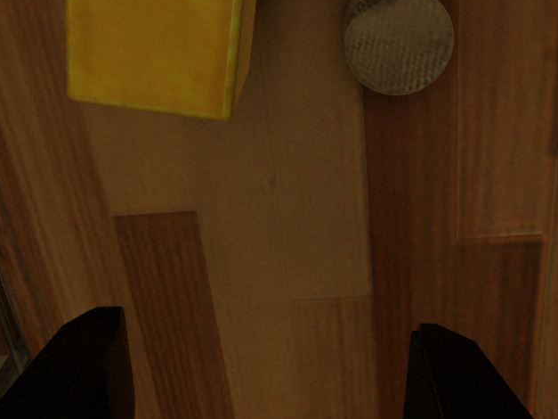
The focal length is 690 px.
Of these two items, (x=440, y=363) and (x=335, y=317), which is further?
(x=335, y=317)

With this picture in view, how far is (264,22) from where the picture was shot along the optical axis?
0.685 ft

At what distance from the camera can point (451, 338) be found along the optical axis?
11.8cm

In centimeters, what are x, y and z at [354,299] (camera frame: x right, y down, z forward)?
(2.8, 3.3, 25.3)

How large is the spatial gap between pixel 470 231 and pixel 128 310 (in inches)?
5.11

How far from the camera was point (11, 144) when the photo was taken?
23.3 cm

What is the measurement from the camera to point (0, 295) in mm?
721

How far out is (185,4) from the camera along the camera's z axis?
0.107 m

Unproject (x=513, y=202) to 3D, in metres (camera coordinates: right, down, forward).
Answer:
(0.079, -0.002, 0.231)

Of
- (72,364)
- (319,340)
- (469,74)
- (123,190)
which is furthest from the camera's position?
(319,340)

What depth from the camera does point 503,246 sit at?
23.9 cm

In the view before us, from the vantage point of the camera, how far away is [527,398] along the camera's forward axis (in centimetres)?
27.0

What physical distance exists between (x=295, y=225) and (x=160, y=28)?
0.138 m

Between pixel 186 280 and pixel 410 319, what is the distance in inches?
3.34

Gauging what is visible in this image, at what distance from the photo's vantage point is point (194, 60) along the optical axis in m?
0.111

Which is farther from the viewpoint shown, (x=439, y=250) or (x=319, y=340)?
(x=319, y=340)

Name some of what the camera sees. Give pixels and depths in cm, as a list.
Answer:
- cylinder [382,48]: 18.0 cm

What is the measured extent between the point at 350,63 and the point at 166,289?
118mm
